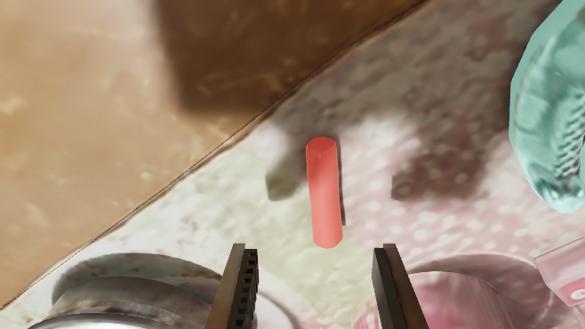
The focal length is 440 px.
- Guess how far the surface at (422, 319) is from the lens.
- 4.0 in
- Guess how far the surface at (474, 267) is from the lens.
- 7.0 in
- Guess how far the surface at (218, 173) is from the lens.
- 6.0 in
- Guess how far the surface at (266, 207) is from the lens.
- 6.3 in
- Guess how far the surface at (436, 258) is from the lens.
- 6.9 in
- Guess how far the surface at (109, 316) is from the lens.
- 6.2 in
